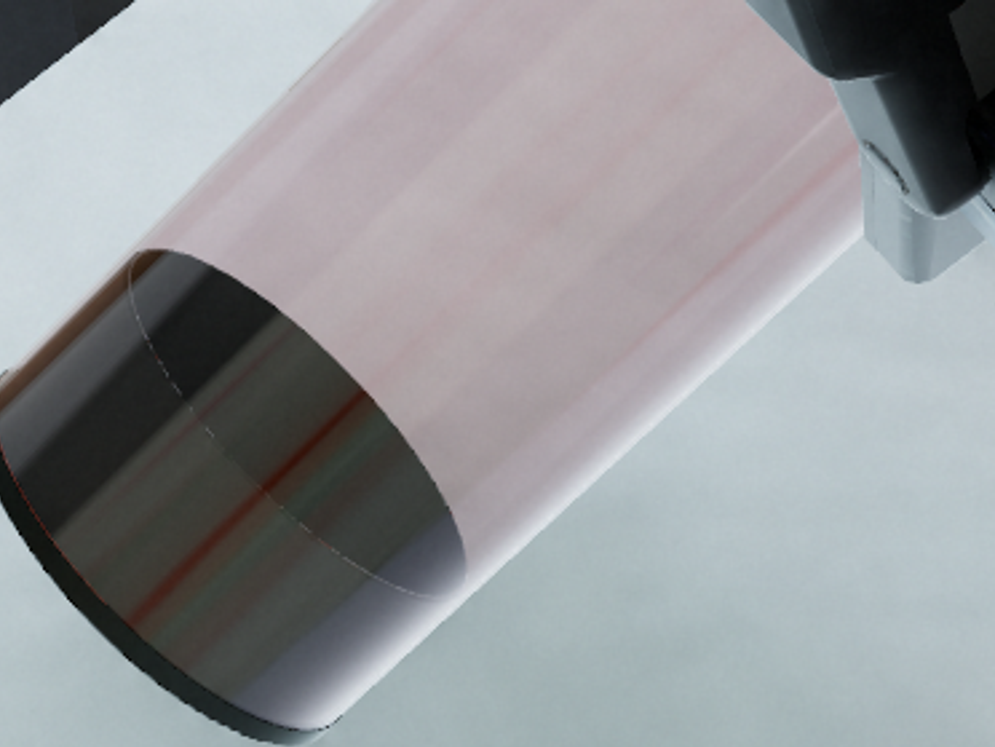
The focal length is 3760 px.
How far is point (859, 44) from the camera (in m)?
0.26
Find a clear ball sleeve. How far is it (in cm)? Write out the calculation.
Position in the image: (632, 156)
Edges: (250, 125), (585, 488)
Apparent span = √((585 - 250)² + (488 - 125)²) = 494 px
Actual span ≈ 4.4 cm
Depth = focal length × actual span / apparent span = 3760 × 4.4 / 494 = 33.5 cm
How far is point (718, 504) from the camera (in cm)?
40.7
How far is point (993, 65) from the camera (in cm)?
27.4
